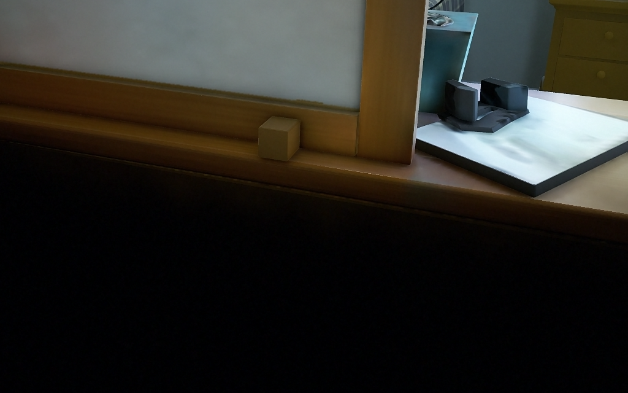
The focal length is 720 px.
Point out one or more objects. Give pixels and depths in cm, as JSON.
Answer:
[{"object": "white board", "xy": [496, 145], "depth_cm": 93.4}]

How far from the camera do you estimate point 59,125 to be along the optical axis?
3.292 ft

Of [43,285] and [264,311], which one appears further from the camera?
[43,285]

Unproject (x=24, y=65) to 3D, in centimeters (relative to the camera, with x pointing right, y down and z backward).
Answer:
(-43.2, -19.5, -106.8)

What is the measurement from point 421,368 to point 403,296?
4.29 inches

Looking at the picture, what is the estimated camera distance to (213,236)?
98.2 centimetres

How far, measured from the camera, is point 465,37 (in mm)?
1049

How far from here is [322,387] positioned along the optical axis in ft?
3.346

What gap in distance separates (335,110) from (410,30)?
14.6cm

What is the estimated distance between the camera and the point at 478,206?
2.752 feet

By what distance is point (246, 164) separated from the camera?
92.4cm

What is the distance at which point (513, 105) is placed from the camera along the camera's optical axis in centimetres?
103.9

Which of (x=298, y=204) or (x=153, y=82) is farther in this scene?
(x=153, y=82)

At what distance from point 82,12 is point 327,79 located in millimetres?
366

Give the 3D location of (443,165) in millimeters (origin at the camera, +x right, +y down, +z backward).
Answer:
(164, -39, -908)

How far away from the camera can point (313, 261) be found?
0.944 m

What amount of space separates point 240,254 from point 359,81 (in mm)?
285

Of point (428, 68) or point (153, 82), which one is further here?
point (428, 68)
